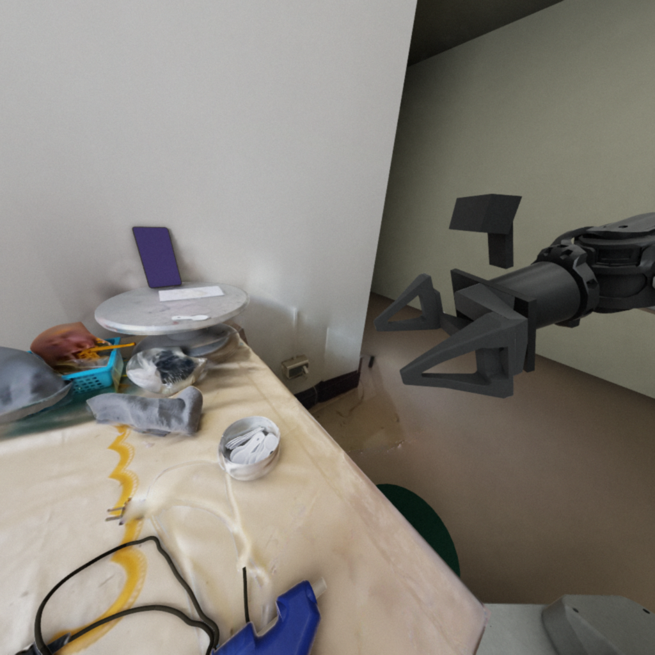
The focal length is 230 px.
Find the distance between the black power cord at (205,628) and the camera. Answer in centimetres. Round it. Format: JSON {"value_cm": 24}
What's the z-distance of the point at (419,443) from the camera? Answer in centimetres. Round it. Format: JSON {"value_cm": 137}
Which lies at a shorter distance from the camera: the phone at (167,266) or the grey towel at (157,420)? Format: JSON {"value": "grey towel"}
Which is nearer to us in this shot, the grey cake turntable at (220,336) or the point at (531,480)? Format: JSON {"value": "grey cake turntable at (220,336)"}
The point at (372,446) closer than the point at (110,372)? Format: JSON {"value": false}
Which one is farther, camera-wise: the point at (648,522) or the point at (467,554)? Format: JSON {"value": "point at (648,522)"}
